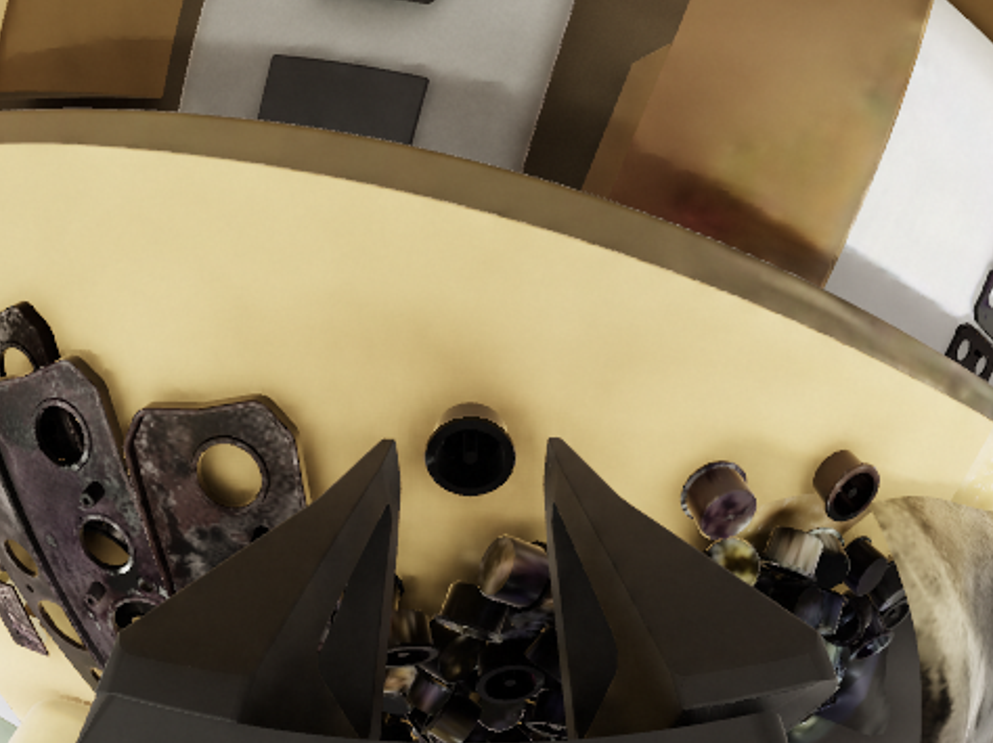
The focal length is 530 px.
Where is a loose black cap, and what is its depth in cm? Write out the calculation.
Location: (457, 463)
Edge pixels: (470, 401), (470, 496)
Apparent size = 496 - 401 = 95 px
Physical size ≈ 2.2 cm
Depth = focal length · physical size / apparent size = 530 · 2.2 / 95 = 12.3 cm
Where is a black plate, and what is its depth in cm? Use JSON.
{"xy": [70, 488], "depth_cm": 11.9}
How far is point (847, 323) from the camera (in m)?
0.119
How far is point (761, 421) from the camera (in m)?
0.129
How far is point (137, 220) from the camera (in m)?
0.099
